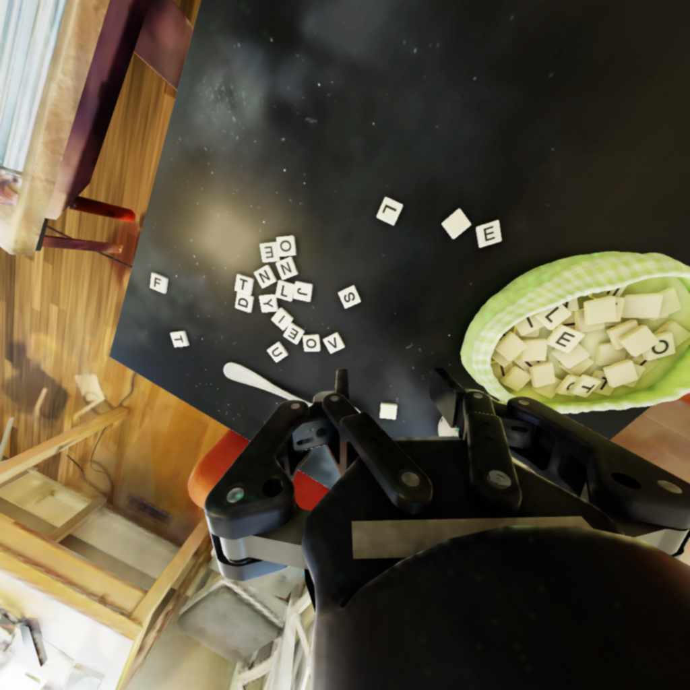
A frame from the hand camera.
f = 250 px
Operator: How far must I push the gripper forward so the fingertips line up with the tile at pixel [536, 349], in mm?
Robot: 42mm
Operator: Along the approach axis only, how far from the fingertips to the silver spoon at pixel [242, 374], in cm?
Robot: 12.4cm
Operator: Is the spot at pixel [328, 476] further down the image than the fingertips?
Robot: yes
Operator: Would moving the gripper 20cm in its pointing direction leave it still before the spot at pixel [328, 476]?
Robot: no
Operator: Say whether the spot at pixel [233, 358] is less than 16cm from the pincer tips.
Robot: no
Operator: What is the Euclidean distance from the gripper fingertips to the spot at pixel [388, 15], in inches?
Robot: 11.2in
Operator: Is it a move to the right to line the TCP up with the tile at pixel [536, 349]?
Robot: yes
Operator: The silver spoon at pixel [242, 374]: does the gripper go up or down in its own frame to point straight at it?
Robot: down
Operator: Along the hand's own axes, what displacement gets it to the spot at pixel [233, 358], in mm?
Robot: 163mm to the left, 34mm down and 128mm forward
